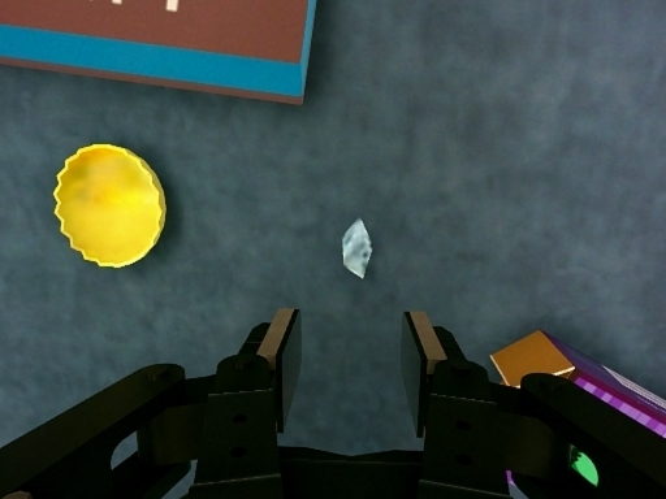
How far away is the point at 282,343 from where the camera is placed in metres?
0.12

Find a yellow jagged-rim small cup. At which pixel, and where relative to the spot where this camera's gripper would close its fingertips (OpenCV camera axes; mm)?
[113, 183], offset (-104, -60, 61)

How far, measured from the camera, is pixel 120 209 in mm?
214

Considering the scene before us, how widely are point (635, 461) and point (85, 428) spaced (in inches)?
3.78

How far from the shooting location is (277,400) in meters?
0.12

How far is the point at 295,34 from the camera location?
148 mm

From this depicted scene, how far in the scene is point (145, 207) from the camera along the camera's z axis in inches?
8.40

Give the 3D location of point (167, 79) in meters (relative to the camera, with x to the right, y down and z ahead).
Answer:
(-0.068, -0.069, 0.191)

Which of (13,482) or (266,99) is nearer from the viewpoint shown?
(13,482)

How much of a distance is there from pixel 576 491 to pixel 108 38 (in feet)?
0.59

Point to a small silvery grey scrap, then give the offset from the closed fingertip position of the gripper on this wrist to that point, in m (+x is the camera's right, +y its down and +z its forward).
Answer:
[359, 250], offset (0.006, -0.030, 0.061)

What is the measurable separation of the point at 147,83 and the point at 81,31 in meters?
0.05

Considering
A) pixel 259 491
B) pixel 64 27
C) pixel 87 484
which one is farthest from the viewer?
pixel 64 27

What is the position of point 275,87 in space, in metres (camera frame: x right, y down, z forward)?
(-0.022, -0.062, 0.180)

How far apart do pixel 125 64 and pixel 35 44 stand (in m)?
0.03

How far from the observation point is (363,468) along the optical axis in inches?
3.04

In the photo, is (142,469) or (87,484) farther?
(142,469)

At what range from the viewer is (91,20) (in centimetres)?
15.1

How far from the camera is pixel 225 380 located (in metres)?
0.10
